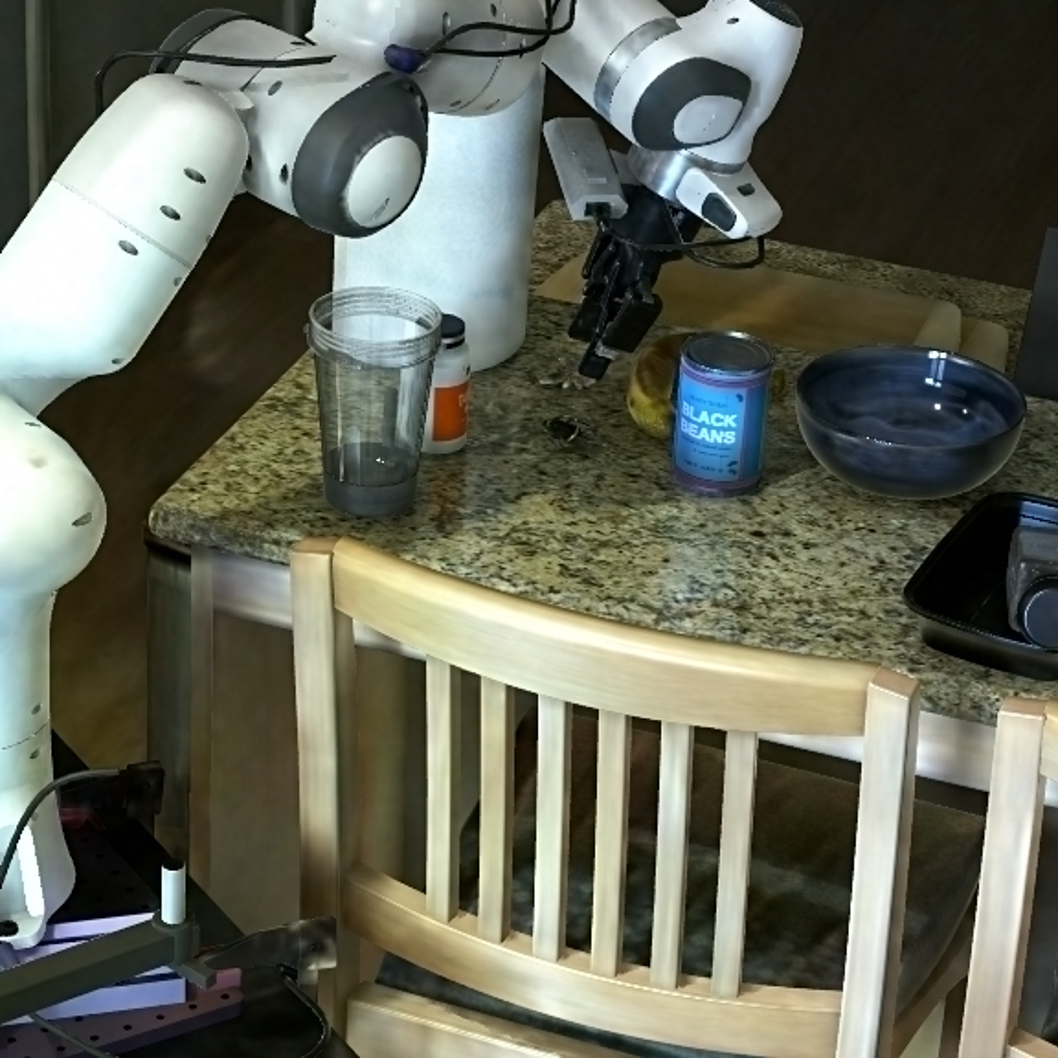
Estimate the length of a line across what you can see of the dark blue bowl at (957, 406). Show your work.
Physical size: about 17.8 cm
Edges: (799, 422), (1023, 422)
Apparent size = 1023 - 799 = 224 px
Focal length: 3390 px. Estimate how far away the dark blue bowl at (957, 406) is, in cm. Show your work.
Depth = focal length * physical size / apparent size = 3390 * 17.8 / 224 = 269.4 cm
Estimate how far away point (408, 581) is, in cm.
240.4
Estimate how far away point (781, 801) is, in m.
2.920
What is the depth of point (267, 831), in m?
2.896
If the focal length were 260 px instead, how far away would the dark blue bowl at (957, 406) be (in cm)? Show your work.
Depth = focal length * physical size / apparent size = 260 * 17.8 / 224 = 20.7 cm
